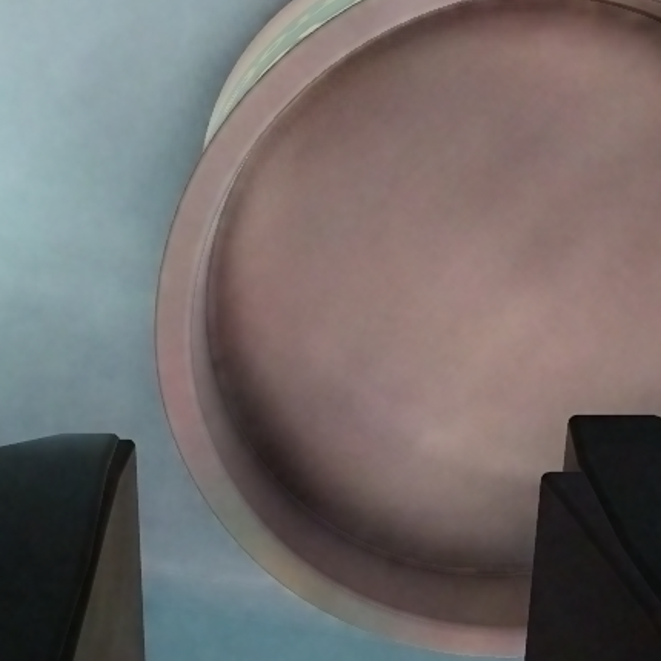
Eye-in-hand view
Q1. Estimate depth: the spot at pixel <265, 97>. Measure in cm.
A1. Roughly 9 centimetres.

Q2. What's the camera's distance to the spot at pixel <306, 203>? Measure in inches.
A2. The depth is 4 inches.

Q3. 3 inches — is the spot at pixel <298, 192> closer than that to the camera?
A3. Nope

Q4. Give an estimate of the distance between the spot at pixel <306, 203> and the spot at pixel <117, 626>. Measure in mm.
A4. Around 52 millimetres, point to point.

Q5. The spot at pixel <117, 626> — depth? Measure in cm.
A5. Maybe 6 centimetres.

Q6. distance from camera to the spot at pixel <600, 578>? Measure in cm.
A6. Around 6 centimetres.

